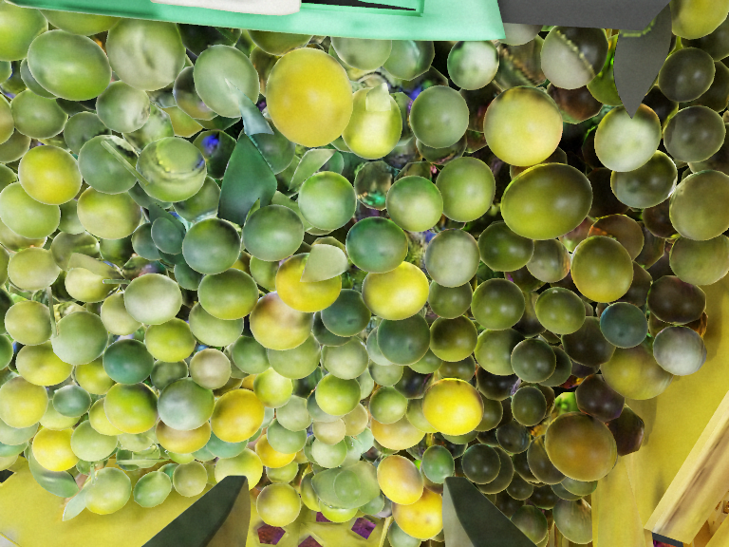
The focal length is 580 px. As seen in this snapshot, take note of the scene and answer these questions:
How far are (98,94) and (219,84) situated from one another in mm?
45

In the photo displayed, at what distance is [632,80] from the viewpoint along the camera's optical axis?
0.557 feet

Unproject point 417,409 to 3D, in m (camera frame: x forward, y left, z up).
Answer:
(0.271, -0.025, -0.064)

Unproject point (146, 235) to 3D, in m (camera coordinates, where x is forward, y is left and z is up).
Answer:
(0.232, 0.088, 0.015)

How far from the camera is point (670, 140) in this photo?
0.608 feet

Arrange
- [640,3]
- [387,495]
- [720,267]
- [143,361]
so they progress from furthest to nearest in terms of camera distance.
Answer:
1. [387,495]
2. [143,361]
3. [720,267]
4. [640,3]

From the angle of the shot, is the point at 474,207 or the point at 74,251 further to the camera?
the point at 74,251

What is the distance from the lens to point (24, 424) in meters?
0.26

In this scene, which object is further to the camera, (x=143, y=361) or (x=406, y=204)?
(x=143, y=361)

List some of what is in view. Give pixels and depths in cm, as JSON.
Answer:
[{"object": "yellow calamansi", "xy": [228, 417], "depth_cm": 26.1}, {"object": "green fruit", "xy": [270, 234], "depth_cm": 18.9}]

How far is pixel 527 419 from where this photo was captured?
0.798 ft

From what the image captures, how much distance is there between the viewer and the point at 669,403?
0.23m

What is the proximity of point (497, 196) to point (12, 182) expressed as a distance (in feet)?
0.67

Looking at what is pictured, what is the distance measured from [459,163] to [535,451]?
13.8 centimetres

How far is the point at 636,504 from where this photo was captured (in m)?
0.24

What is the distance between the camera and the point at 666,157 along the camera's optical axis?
192 mm

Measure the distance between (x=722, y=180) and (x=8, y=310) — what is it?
0.924 ft

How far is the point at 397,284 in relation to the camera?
202 mm
